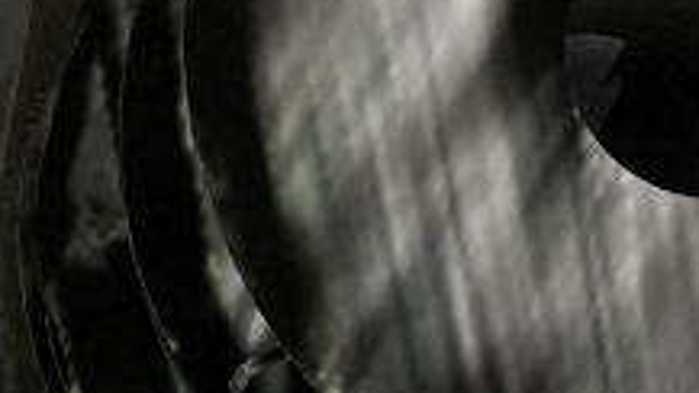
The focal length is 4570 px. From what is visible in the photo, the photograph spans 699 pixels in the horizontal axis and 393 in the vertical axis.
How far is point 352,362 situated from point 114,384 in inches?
5.43

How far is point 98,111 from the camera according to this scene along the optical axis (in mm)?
978

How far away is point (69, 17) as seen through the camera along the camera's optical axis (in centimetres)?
127.3

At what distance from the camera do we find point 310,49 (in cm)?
85.0

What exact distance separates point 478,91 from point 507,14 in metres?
0.016

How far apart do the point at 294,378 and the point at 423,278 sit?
67 mm

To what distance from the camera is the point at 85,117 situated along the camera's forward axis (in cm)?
97.7

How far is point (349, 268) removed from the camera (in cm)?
84.0

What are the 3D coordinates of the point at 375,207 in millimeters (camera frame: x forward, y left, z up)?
(844, -5, -2)

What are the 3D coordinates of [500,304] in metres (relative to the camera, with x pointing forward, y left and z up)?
(0.844, -0.028, -0.020)

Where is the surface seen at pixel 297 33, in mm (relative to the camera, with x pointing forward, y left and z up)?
(850, 10, 30)

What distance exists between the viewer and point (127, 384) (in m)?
0.964

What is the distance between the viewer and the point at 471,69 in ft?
2.805

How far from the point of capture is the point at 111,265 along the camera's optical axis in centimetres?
97.0

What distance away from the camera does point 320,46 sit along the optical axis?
0.850m

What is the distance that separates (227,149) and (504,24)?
0.059 m
